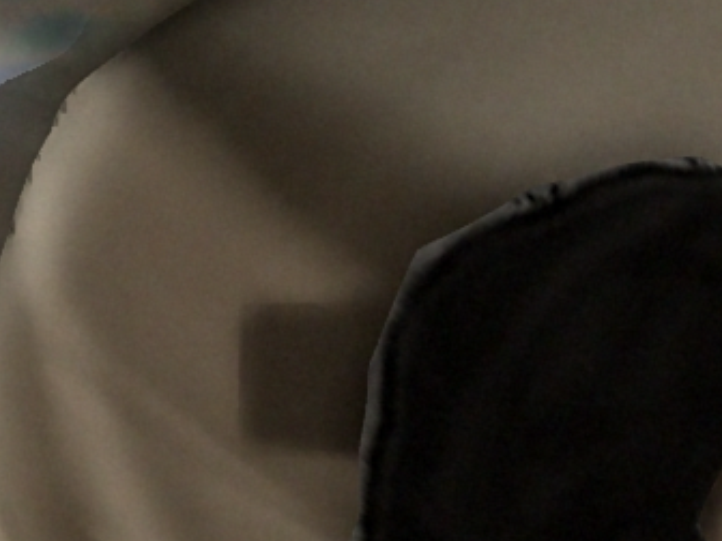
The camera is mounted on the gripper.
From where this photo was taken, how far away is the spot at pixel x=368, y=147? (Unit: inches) Depth: 5.5 inches.
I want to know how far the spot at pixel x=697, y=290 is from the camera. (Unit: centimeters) It's about 11.0 centimeters away.
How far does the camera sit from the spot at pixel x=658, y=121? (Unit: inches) Estimated at 4.9 inches.
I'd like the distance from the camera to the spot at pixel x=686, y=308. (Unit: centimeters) Roughly 11.1 centimeters from the viewpoint.
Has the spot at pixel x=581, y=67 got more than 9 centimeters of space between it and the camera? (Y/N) Y.
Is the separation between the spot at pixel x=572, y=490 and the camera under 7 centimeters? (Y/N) N.
